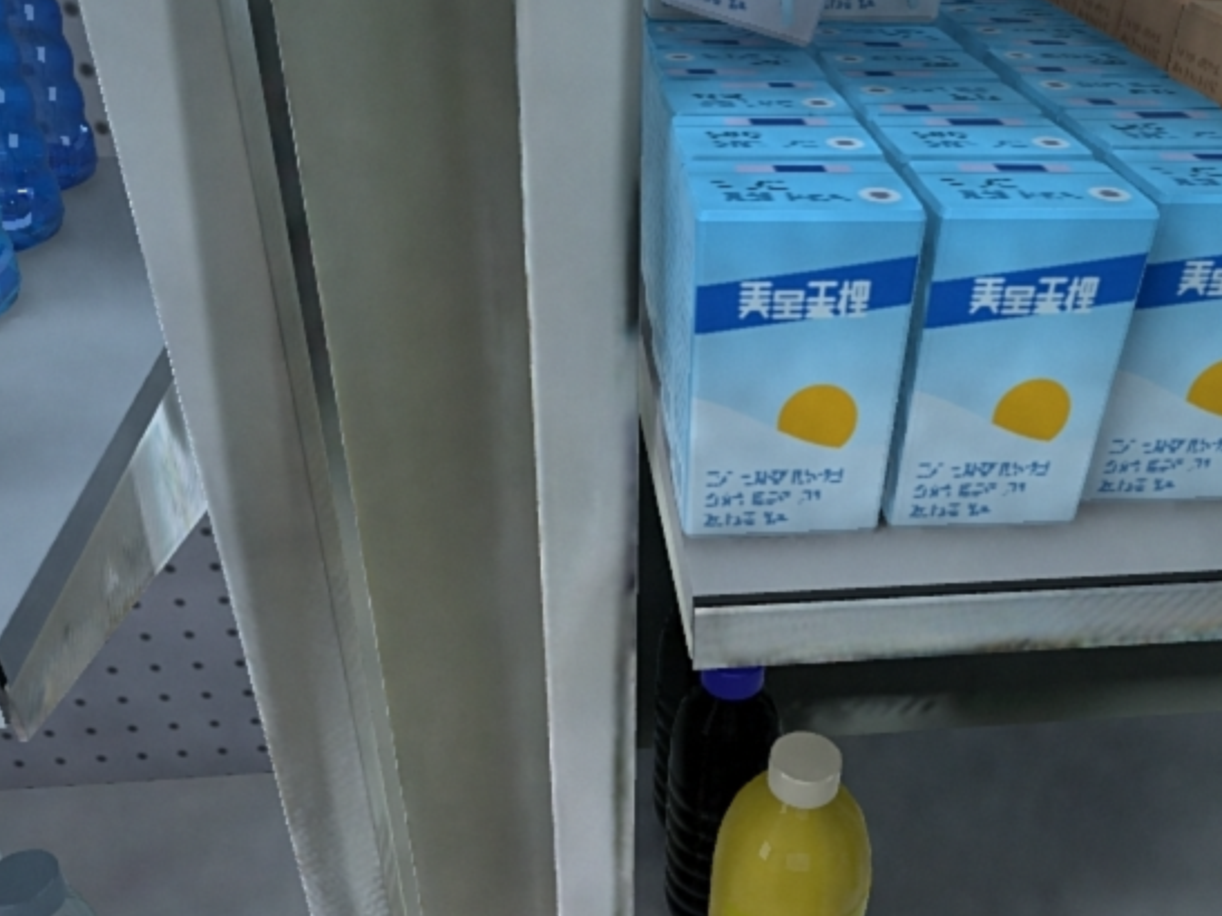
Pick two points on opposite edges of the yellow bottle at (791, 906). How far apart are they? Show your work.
Real size ≈ 7.3 cm
Endpoints: (710, 898), (864, 915)
Size in pixels = √((864 − 710)² + (915 − 898)²) = 155 px
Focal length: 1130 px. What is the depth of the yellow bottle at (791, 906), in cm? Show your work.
Depth = focal length × real size ÷ size in pixels = 1130 × 7.3 ÷ 155 = 53.2 cm
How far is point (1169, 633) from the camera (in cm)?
28.8
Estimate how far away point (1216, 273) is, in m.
0.271
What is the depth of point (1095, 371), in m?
0.273
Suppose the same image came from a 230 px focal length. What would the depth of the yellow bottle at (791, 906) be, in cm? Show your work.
Depth = focal length × real size ÷ size in pixels = 230 × 7.3 ÷ 155 = 10.8 cm
